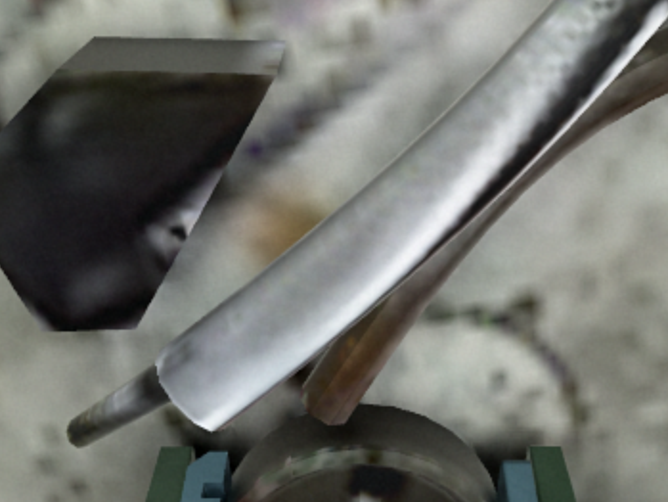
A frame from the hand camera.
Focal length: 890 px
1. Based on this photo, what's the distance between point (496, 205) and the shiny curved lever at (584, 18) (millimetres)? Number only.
23
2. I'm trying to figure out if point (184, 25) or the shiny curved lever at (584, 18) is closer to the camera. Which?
shiny curved lever at (584, 18)
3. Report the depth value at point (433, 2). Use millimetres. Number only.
80
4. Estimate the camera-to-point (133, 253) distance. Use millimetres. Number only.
78
